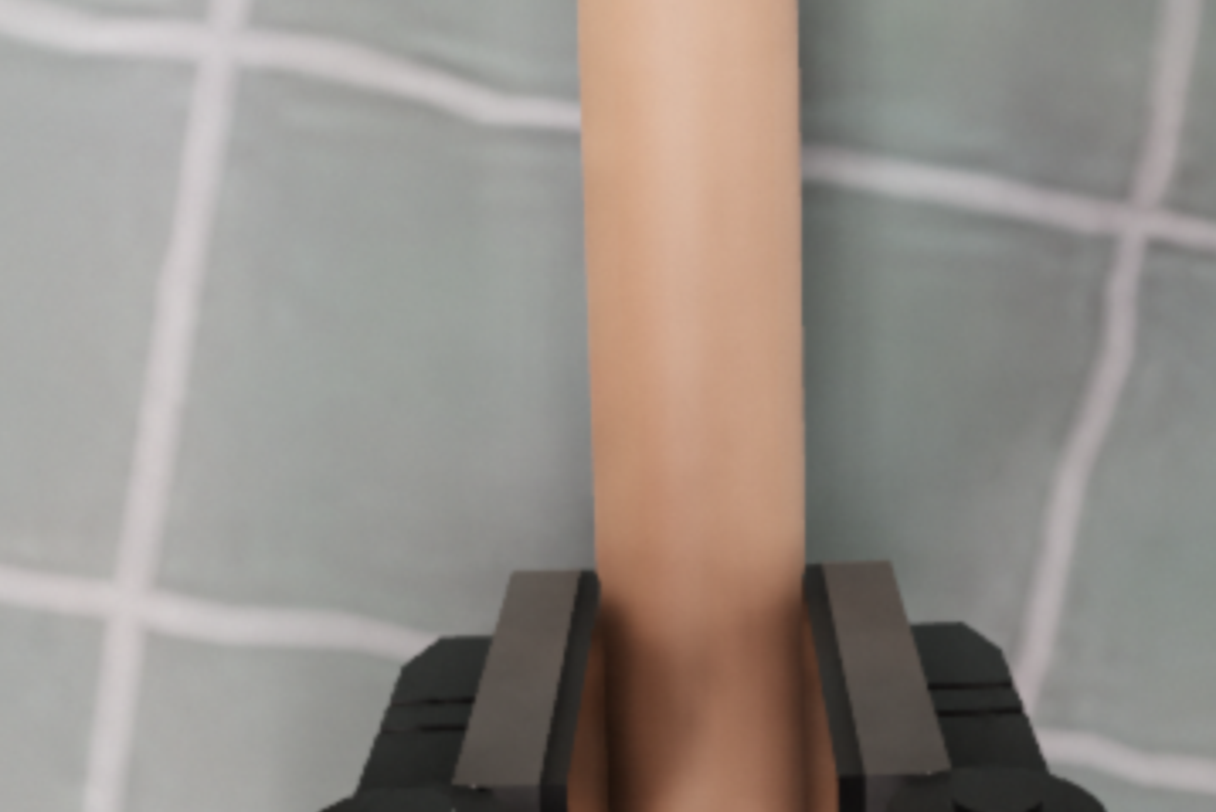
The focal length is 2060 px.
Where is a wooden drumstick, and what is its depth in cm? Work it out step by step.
Position in the image: (728, 450)
Edge pixels: (584, 206), (801, 201)
Size in the image = √((801 − 584)² + (206 − 201)²) = 217 px
True size ≈ 1.5 cm
Distance = focal length × true size / size in the image = 2060 × 1.5 / 217 = 14.2 cm
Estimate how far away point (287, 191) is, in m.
0.170
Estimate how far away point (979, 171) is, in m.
0.174
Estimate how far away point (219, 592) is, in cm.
17.6
